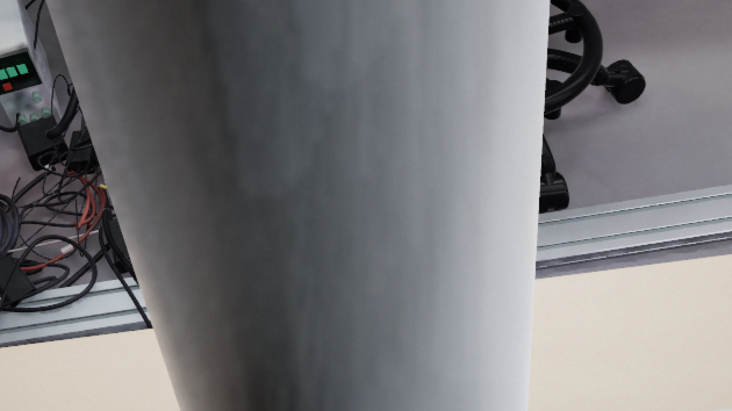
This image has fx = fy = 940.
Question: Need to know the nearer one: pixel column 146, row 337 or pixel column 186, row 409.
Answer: pixel column 186, row 409

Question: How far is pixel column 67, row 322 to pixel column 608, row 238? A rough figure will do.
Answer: about 72 cm

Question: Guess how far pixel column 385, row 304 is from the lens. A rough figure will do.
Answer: about 3 cm

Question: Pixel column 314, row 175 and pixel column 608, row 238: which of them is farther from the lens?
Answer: pixel column 608, row 238

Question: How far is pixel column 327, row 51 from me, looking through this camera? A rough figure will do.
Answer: about 3 cm

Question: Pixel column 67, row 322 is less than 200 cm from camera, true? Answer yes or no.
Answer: yes

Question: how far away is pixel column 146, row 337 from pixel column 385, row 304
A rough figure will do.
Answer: about 43 cm

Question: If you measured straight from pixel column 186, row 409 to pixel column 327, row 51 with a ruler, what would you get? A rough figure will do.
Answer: about 2 cm

